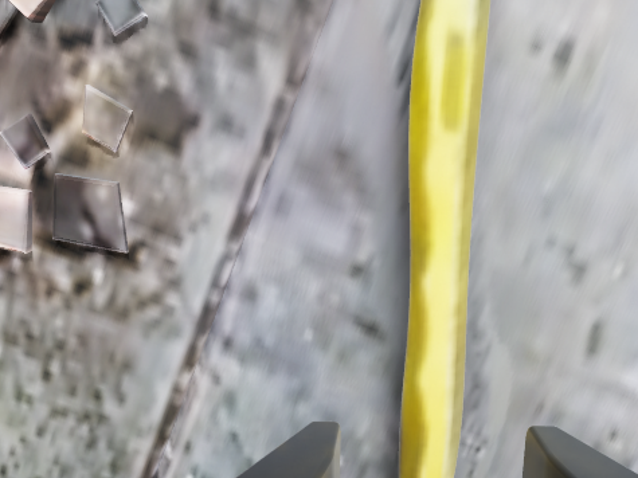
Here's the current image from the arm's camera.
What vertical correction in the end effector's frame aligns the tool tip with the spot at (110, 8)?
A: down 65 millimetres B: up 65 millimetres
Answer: B: up 65 millimetres
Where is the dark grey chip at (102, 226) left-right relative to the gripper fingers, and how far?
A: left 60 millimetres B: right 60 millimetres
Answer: A: left 60 millimetres
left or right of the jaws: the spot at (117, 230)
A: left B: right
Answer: A: left
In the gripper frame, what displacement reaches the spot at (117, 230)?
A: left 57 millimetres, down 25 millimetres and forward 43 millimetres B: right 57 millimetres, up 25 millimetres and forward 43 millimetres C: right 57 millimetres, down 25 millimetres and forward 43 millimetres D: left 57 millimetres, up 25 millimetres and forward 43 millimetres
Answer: D: left 57 millimetres, up 25 millimetres and forward 43 millimetres
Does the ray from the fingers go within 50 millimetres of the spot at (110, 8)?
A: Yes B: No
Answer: B: No
